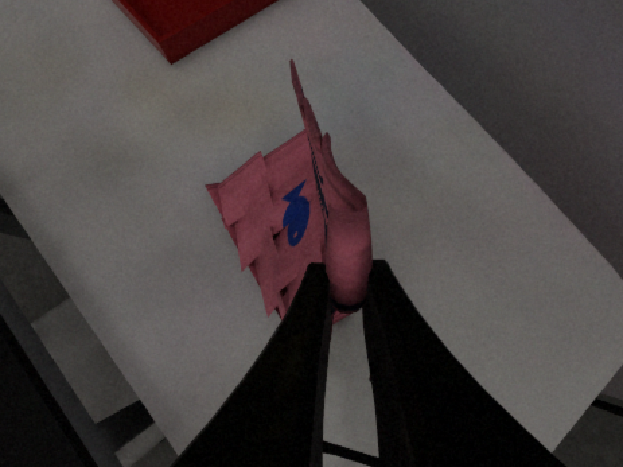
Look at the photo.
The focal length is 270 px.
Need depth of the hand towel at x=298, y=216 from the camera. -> 26.2cm
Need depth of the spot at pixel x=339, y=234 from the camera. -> 6.9cm
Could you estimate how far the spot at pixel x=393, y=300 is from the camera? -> 6.2cm
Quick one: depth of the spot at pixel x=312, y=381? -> 4.6cm
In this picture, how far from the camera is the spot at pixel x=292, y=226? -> 26.2cm
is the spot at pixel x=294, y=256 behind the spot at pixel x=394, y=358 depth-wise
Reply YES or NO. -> YES
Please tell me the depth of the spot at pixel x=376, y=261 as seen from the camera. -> 7.9cm
